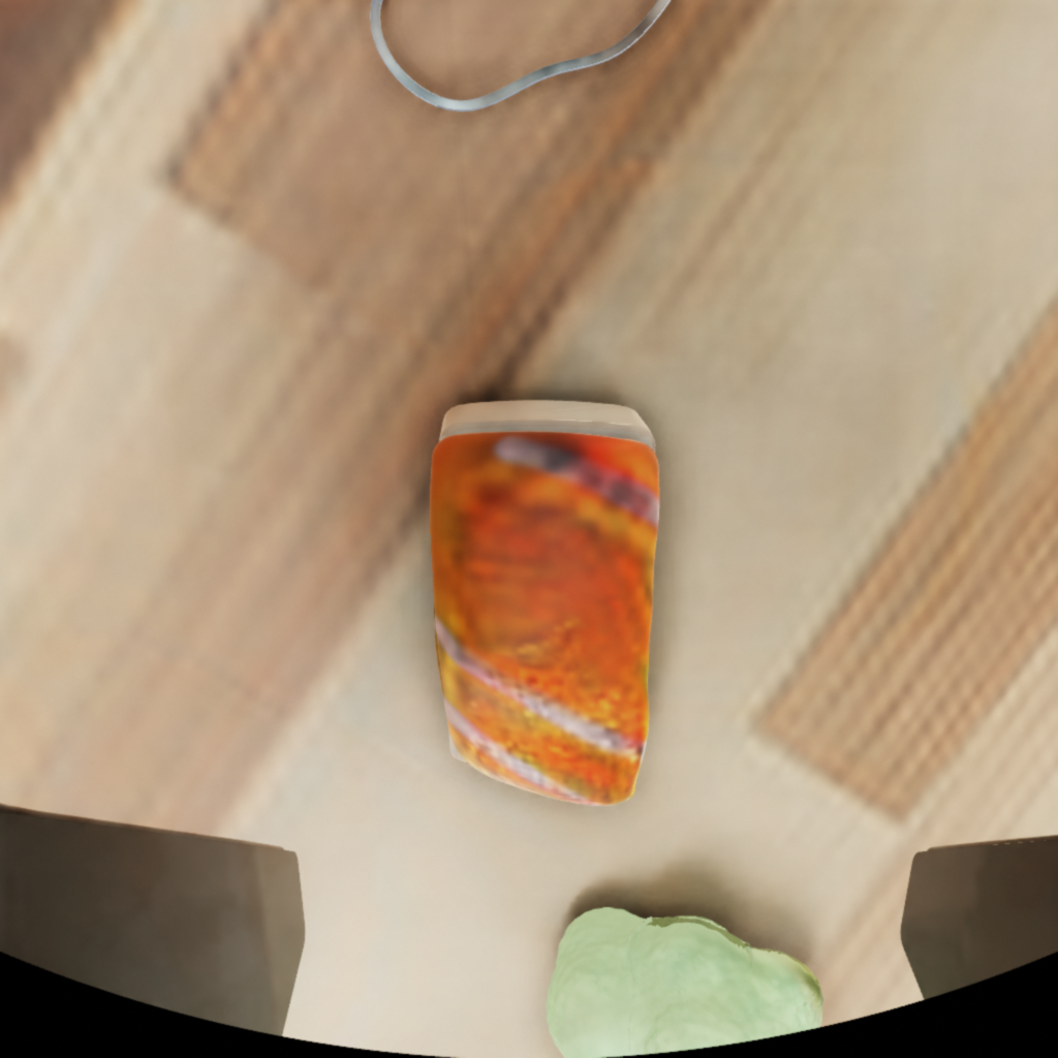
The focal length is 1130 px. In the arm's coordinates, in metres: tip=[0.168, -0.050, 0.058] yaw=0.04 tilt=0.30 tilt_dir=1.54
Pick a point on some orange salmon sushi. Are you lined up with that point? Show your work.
Orange salmon sushi: pixel (587, 496)
Spot straight below the gripper: (580, 768)
Offset right in the picture ≈ 0.000 m
Offset up in the picture ≈ 0.037 m
Picture right, in the arm's axes = (cos(yaw), sin(yaw)) = (cos(0.04), sin(0.04)) = (0.999, 0.040)
Picture up, in the arm's axes = (-sin(yaw), cos(yaw)) = (-0.040, 0.999)
Move = offset right × picture right + offset up × picture up = 0.000 × (0.999, 0.040) + 0.037 × (-0.040, 0.999) = (-0.001, 0.037) m
Target = tip + move = (0.168, -0.050) + (-0.001, 0.037) = (0.167, -0.013) m
Distance to move = √((-0.001)² + 0.037²) = 0.037 m
Lined up (within 0.02 m)? 0.037 ≥ 0.02, so no
